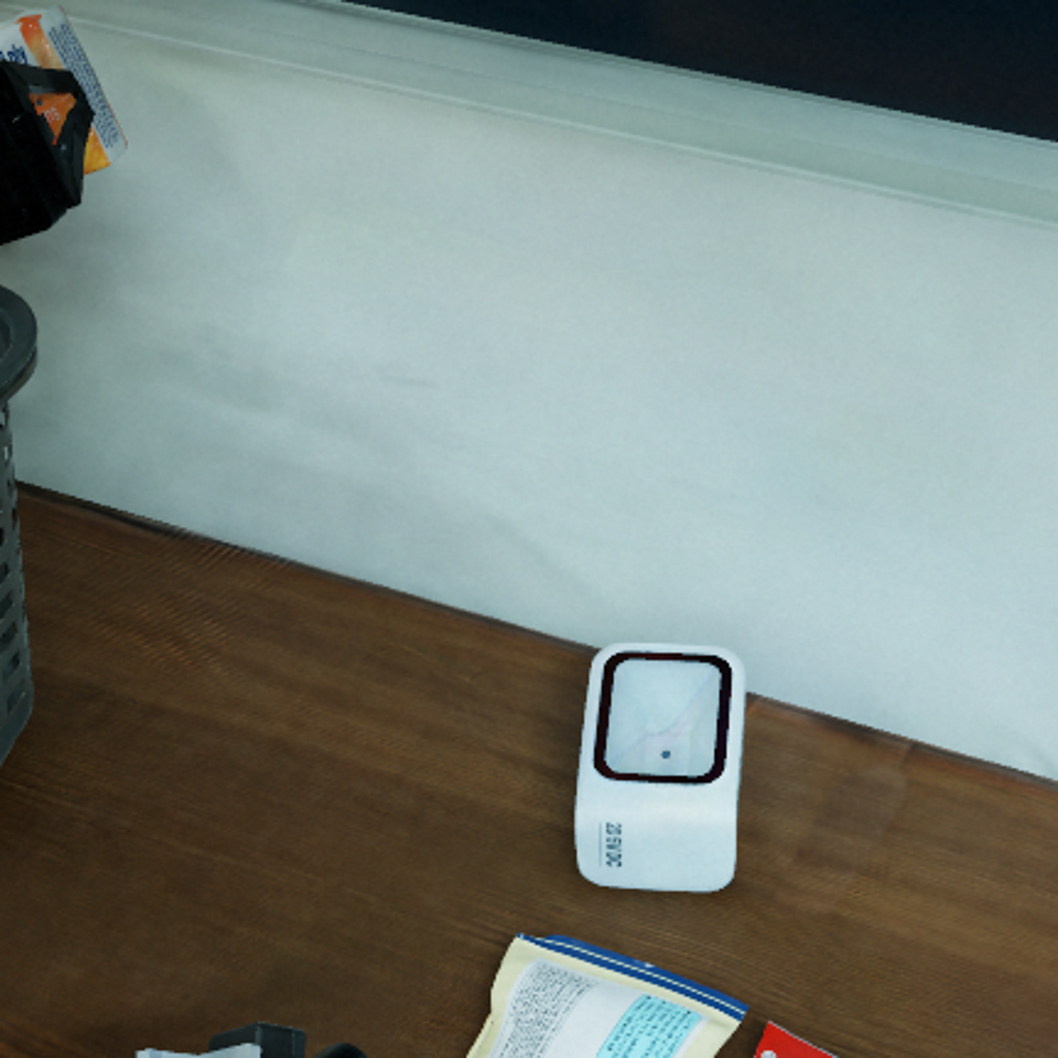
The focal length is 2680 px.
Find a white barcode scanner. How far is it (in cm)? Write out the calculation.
Position in the image: (688, 769)
Opposite edges: (651, 888), (668, 643)
Span in pixels = √((668 - 651)² + (888 - 643)²) = 246 px
True span ≈ 13.8 cm
Distance = focal length × true span / span in pixels = 2680 × 13.8 / 246 = 150.3 cm
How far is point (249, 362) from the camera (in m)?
1.636
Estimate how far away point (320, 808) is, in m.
1.559
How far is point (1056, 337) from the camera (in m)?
1.353
